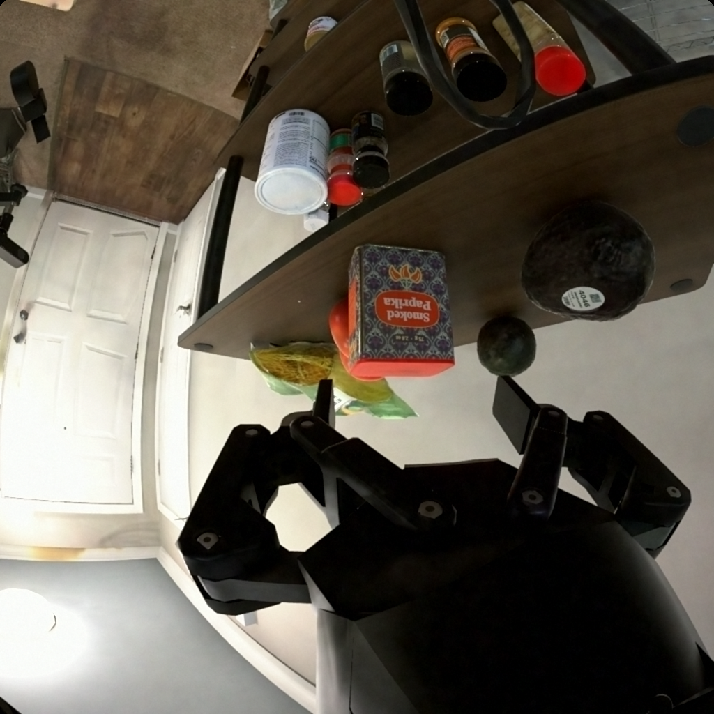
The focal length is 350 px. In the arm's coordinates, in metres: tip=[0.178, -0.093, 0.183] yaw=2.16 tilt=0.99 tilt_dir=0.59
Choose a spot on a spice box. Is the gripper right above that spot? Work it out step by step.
Spice box: at (382, 296)
Where the gripper would land: (403, 224)
Offset right in the picture ≈ -0.012 m
Offset up in the picture ≈ -0.023 m
Picture right, in the arm's axes = (cos(yaw), sin(yaw)) = (cos(2.16), sin(2.16)) = (-0.556, 0.831)
Picture up, in the arm's axes = (-sin(yaw), cos(yaw)) = (-0.831, -0.556)
Move = offset right · picture right + offset up · picture up = -0.012 · (-0.556, 0.831) + (-0.023) · (-0.831, -0.556) = (0.026, 0.003) m
New position = tip + move = (0.178, -0.093) + (0.026, 0.003) = (0.204, -0.090) m
Distance to move = √(0.026² + 0.003²) = 0.026 m
Lined up (within 0.02 m)? 0.026 ≥ 0.02, so no
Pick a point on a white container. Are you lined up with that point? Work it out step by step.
White container: at (298, 141)
Where the gripper would land: (403, 224)
Offset right in the picture ≈ -0.106 m
Offset up in the picture ≈ -0.157 m, after correcting for the viewing angle (in raw pixels, the point is above the landing spot)
Picture right, in the arm's axes = (cos(yaw), sin(yaw)) = (cos(2.16), sin(2.16)) = (-0.556, 0.831)
Picture up, in the arm's axes = (-sin(yaw), cos(yaw)) = (-0.831, -0.556)
Move = offset right · picture right + offset up · picture up = -0.106 · (-0.556, 0.831) + (-0.157) · (-0.831, -0.556) = (0.189, -0.001) m
New position = tip + move = (0.178, -0.093) + (0.189, -0.001) = (0.367, -0.094) m
Distance to move = √(0.189² + (-0.001)²) = 0.189 m
Lined up (within 0.02 m)? 0.189 ≥ 0.02, so no
